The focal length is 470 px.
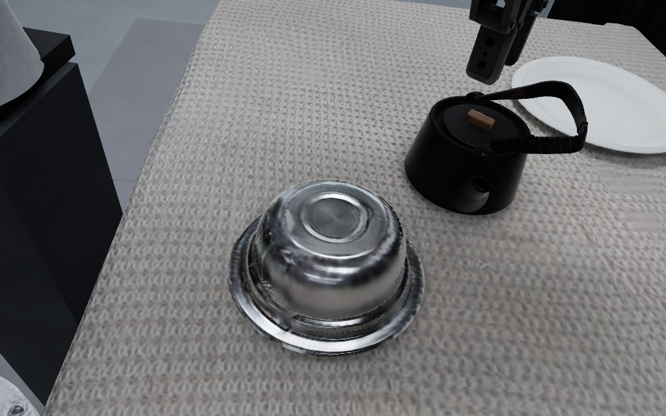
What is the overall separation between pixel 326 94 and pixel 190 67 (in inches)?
5.49

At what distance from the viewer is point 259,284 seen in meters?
0.286

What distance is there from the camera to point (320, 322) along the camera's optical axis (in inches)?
10.70

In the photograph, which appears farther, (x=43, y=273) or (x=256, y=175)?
(x=43, y=273)

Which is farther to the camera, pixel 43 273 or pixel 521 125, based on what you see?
pixel 43 273

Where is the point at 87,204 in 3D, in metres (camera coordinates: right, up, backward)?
(-0.272, 0.004, -0.520)

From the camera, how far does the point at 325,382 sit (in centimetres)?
26.2

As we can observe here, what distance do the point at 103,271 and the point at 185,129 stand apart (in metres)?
0.146

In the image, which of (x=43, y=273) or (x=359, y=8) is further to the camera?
(x=359, y=8)

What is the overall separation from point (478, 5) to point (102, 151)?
43.8 cm

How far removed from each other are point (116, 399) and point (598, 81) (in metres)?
0.569

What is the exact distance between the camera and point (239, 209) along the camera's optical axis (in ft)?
1.119

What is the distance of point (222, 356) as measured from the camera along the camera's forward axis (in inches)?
10.43

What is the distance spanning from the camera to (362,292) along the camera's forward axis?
26.4 cm

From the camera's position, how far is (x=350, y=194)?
299 millimetres

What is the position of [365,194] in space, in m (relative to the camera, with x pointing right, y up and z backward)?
(0.021, 0.009, -0.300)

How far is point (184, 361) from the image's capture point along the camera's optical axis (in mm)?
260
